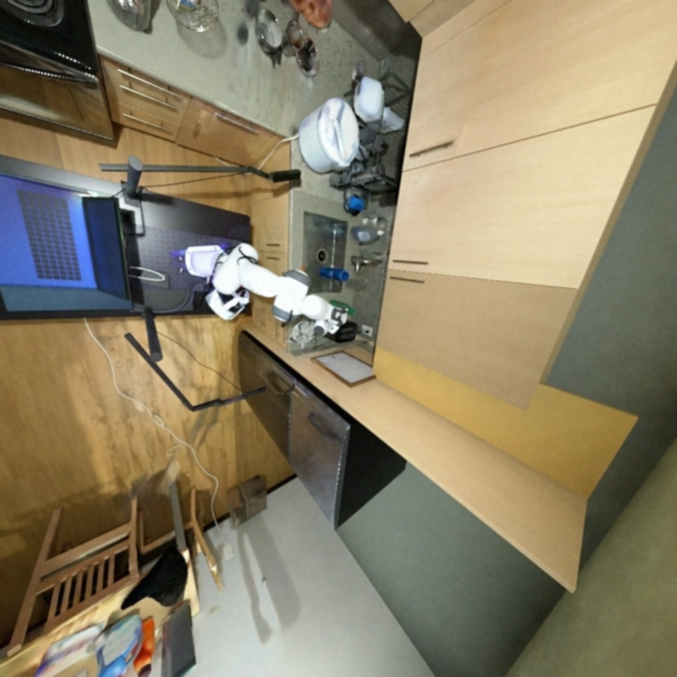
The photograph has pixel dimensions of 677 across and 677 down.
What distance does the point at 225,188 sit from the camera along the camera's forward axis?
1.856 metres

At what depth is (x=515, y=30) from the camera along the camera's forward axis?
2.408 feet

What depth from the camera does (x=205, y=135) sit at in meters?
1.366

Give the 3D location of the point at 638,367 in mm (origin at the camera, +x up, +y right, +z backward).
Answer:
(-109, 1139, -853)

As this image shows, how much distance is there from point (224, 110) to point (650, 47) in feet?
4.903

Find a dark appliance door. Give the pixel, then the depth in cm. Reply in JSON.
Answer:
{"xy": [326, 436], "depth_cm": 113.3}

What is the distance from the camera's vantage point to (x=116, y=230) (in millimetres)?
799

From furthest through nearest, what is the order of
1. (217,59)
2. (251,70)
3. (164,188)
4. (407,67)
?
(164,188) → (407,67) → (251,70) → (217,59)

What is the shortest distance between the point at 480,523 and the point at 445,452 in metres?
0.966

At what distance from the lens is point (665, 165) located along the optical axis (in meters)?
0.753

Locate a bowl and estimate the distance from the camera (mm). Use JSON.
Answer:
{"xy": [267, 20], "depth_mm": 1031}

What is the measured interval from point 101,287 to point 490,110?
1.664 metres

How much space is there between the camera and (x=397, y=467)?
163.9cm

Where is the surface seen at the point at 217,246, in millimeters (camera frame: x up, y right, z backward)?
(506, -670, -1242)

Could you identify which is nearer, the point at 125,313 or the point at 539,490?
the point at 539,490

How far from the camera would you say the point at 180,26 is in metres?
0.890

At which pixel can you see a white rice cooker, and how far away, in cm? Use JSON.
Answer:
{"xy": [326, 149], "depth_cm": 117.0}

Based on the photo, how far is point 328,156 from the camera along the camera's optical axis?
1.203m

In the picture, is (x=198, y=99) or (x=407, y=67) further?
(x=407, y=67)

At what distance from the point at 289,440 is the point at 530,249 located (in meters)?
1.642
